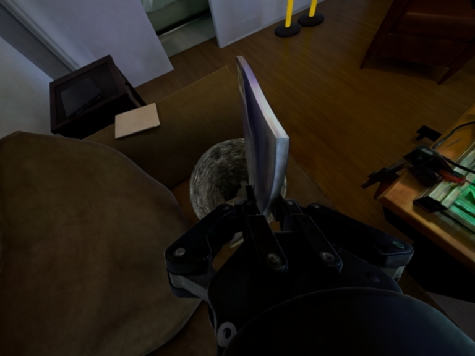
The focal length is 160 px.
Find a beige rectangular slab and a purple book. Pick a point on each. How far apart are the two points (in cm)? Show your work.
Beige rectangular slab: at (130, 122), depth ≈ 63.8 cm
Purple book: at (265, 156), depth ≈ 12.5 cm
Gap across the image ≈ 50.8 cm
Depth gap = 63.8 - 12.5 = 51.3 cm
Distance = sqrt(gap across the image^2 + depth gap^2) = sqrt(50.8^2 + 51.3^2) = 72.2 cm
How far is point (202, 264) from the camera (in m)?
0.074
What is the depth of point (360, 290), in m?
0.038
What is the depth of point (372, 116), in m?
1.331
